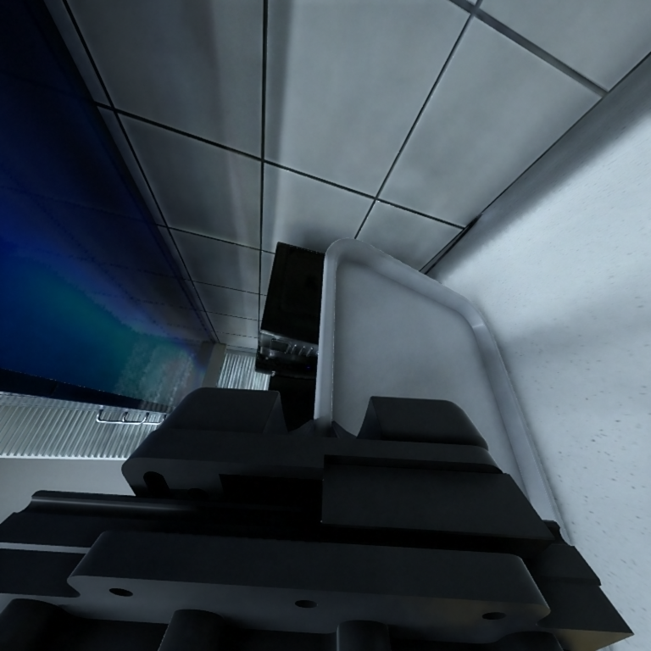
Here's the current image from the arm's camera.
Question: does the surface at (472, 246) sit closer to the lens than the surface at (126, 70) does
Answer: No

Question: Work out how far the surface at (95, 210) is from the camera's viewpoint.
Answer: 0.316 metres

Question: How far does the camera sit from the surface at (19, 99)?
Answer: 0.213 metres

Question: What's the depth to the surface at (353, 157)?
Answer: 0.329 metres

